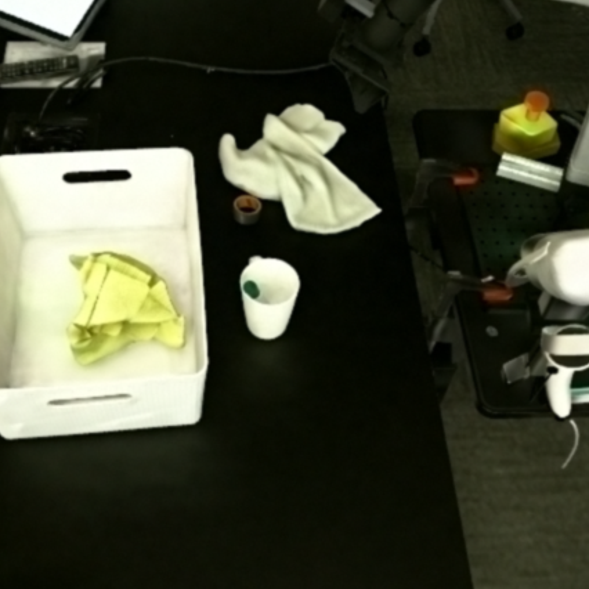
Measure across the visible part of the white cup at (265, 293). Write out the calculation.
Real size ≈ 11.6 cm
Edge pixels: (254, 334), (276, 260)
Size in pixels = sqrt((276 - 254)^2 + (334 - 260)^2) = 77 px
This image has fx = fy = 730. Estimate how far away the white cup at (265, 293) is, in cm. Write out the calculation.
Distance from the camera = focal length * real size / size in pixels = 730 * 11.6 / 77 = 110.0 cm
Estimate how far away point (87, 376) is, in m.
1.027
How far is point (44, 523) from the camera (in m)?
0.910
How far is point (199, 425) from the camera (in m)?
0.996
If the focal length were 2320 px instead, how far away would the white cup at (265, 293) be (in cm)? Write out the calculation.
Distance from the camera = focal length * real size / size in pixels = 2320 * 11.6 / 77 = 349.5 cm
